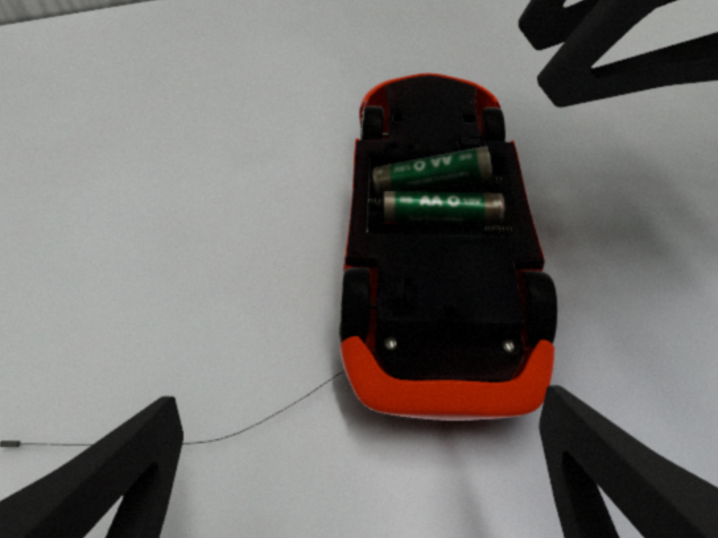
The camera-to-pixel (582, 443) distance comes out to 10.2 cm.
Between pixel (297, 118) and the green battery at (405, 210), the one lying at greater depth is pixel (297, 118).
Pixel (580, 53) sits 15.7 cm from the camera.
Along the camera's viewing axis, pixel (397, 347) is 17.1 cm out.
